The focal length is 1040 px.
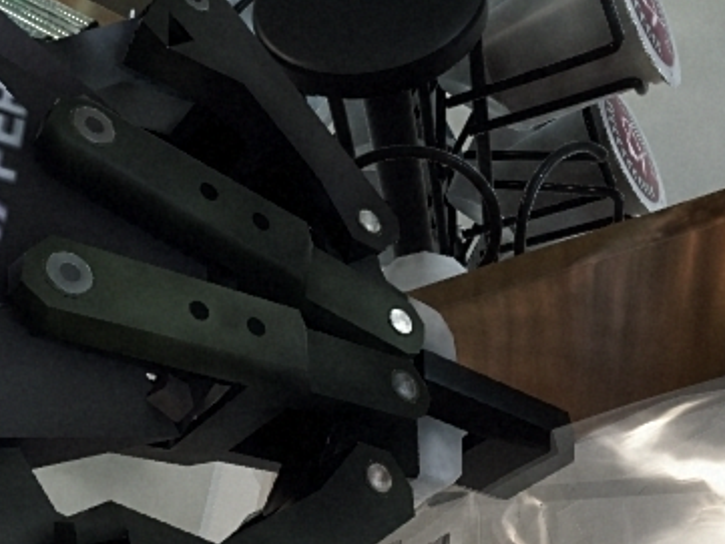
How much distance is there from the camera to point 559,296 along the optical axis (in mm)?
205

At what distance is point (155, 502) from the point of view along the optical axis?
593mm

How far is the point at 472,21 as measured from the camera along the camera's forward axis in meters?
0.285

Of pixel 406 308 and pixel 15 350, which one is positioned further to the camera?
pixel 406 308

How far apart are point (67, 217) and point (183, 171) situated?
18 mm

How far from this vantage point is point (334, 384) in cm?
15.4

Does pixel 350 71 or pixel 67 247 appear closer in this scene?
pixel 67 247

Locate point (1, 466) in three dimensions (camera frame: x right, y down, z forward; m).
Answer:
(-0.044, 0.024, 0.125)

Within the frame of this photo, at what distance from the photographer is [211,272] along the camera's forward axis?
0.560 feet

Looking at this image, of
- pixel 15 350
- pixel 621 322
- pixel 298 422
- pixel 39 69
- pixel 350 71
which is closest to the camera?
pixel 15 350

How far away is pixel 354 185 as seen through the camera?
183 millimetres

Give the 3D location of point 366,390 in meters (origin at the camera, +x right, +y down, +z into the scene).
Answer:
(0.001, 0.018, 0.158)

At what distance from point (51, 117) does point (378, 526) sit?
72mm

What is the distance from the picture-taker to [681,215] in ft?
0.619

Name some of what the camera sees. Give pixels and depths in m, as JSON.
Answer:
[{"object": "black coffee pod rack", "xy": [380, 31], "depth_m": 0.285}]

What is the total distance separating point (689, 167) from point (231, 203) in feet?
1.926

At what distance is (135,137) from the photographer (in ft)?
0.490

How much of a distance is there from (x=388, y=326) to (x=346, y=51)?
0.132 metres
